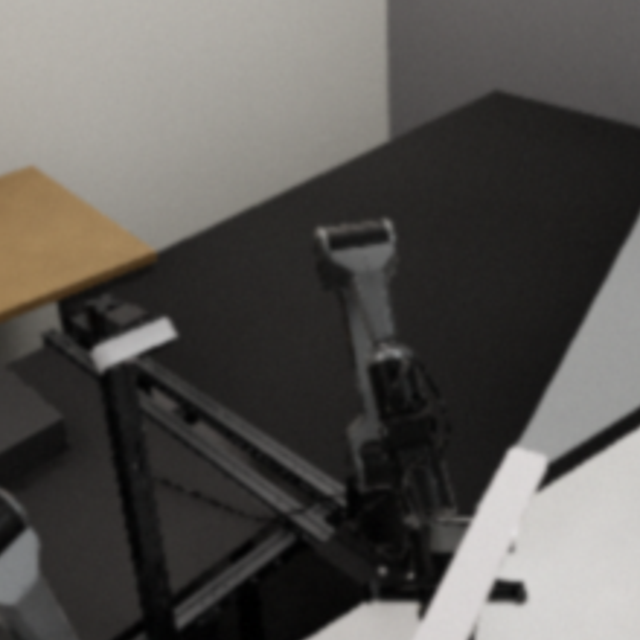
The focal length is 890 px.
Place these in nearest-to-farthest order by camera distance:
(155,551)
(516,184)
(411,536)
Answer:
(411,536), (155,551), (516,184)

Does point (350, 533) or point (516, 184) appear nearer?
point (350, 533)

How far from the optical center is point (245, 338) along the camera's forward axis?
6.083 ft

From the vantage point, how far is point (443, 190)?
240.2 cm

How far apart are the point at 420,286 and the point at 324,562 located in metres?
0.850

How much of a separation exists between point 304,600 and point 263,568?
0.889m

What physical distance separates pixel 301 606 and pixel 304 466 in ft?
2.697

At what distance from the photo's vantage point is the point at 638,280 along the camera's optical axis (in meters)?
1.996

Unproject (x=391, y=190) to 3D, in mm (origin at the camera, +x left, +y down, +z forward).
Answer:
(-180, -348, 2416)

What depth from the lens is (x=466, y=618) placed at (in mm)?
797

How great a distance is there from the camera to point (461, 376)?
173.7cm

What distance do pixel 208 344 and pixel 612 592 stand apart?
87.2cm

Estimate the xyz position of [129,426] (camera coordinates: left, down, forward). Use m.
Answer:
(0.214, 0.118, 0.997)

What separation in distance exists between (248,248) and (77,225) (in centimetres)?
45.4

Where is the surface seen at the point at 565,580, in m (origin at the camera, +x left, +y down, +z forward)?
(-0.300, 0.323, 1.270)

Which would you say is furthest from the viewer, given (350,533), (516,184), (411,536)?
(516,184)

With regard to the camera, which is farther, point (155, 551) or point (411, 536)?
point (155, 551)

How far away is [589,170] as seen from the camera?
246.4cm

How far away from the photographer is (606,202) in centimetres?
230.6

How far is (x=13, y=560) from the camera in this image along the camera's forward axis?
0.750m

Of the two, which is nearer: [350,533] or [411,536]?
[411,536]

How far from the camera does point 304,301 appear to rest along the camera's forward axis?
1969mm
